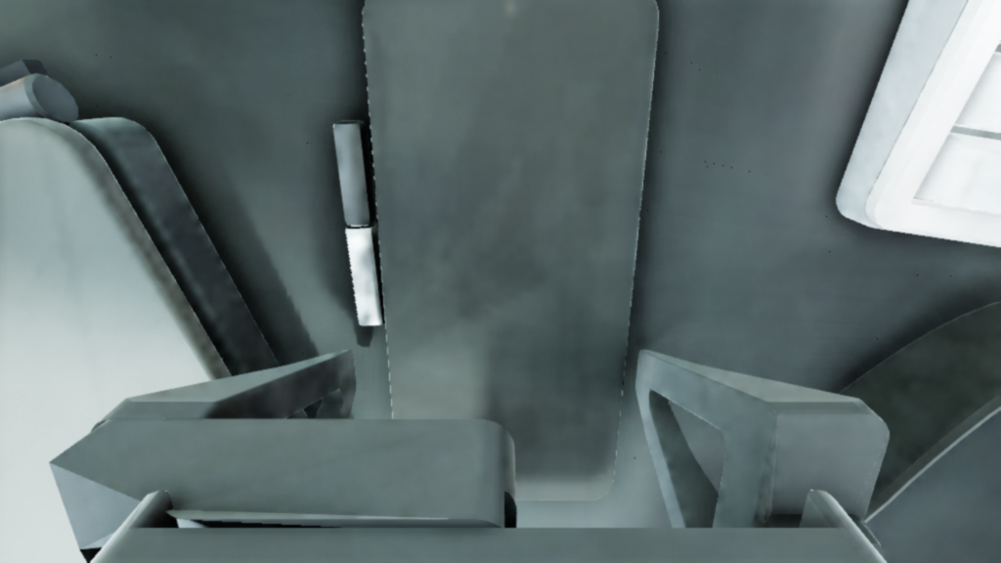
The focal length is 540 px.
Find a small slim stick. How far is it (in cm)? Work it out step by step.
Position in the image: (364, 248)
Edge pixels: (348, 120), (374, 325)
Size in the image = √((374 − 348)² + (325 − 120)²) = 207 px
True size ≈ 6.1 cm
Depth = focal length × true size / size in the image = 540 × 6.1 / 207 = 15.9 cm
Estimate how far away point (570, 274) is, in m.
0.16
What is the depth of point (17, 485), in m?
0.16
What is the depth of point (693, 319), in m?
0.18
